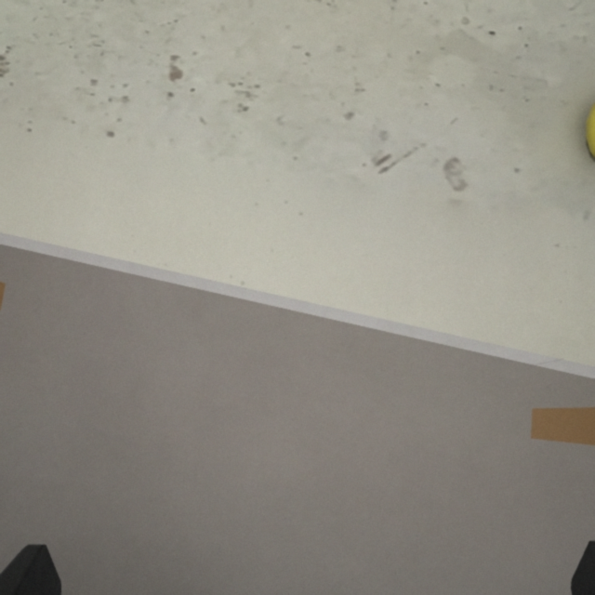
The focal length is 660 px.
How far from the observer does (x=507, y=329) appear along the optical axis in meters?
0.251

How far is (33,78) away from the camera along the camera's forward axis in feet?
0.879

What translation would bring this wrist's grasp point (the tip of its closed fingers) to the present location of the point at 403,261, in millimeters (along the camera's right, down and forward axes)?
(38, -59, 143)

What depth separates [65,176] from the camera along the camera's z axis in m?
0.261

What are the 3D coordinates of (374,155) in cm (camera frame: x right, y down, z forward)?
(3.1, -5.6, 26.3)

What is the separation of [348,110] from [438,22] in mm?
54

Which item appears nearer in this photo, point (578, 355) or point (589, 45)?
point (578, 355)

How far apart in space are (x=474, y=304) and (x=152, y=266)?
0.125 metres

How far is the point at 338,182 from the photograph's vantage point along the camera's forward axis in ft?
0.855

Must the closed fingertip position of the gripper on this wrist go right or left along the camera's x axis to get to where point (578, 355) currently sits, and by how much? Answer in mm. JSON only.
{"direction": "right", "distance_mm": 103}

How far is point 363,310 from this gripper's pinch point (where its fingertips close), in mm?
147

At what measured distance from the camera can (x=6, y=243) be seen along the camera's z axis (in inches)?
11.01

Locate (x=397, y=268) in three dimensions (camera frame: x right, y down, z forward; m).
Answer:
(0.039, -0.011, 0.255)

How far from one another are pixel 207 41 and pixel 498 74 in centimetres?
12.0

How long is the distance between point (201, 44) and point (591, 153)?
0.537 feet

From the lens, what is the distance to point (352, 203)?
0.259 metres

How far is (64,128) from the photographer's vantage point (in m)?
0.264

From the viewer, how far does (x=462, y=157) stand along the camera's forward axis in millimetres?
263

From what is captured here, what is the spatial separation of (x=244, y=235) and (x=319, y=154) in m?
0.044

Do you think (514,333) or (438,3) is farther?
(438,3)

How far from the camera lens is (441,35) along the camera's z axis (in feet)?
0.891

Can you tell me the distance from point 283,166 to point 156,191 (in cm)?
5.1

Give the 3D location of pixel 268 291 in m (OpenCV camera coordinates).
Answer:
(-0.011, -0.002, 0.253)
